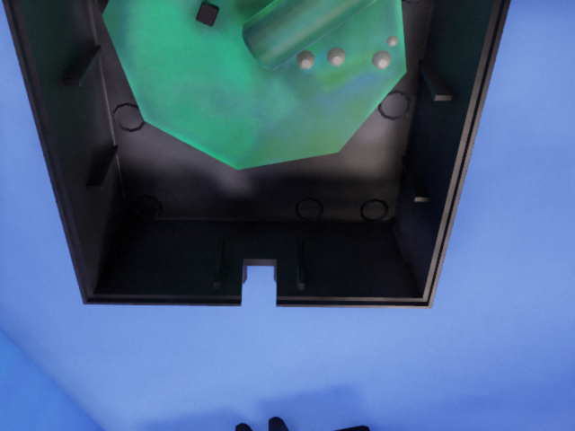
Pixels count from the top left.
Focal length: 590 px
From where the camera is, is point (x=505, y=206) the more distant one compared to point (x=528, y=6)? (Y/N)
Y

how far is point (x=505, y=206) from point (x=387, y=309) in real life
about 4.2 cm

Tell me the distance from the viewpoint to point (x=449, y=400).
about 18.7 cm

